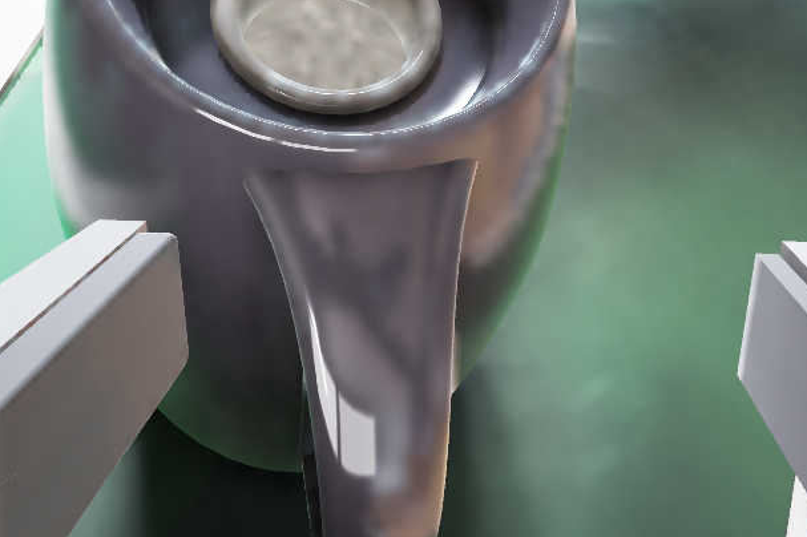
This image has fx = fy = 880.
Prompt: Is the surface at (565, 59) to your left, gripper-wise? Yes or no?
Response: No

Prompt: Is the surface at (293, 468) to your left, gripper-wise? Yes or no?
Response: Yes

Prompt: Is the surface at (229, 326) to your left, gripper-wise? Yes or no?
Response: Yes

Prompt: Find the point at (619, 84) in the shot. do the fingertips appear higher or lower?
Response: Lower

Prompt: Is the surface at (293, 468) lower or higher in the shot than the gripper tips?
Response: Lower

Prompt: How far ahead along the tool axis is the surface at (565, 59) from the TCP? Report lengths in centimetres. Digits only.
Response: 8.1

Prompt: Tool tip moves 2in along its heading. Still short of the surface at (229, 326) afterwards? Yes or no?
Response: Yes

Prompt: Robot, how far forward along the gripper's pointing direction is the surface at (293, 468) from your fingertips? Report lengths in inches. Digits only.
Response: 6.2

